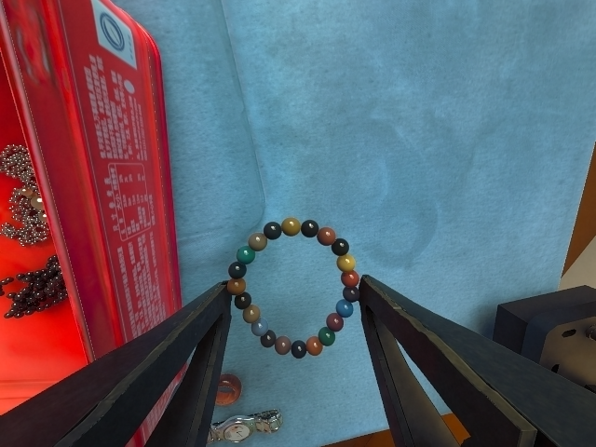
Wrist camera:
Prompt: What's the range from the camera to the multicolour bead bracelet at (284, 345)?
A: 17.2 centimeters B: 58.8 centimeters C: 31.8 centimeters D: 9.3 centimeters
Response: D

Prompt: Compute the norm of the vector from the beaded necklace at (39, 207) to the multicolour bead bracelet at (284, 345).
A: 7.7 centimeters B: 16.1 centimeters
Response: B

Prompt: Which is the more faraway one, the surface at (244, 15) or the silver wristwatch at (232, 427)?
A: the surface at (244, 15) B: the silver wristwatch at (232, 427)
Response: B

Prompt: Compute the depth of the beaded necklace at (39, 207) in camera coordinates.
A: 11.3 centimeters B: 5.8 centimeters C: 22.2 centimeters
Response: A

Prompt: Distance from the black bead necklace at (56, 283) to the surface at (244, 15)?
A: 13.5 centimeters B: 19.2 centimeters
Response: B

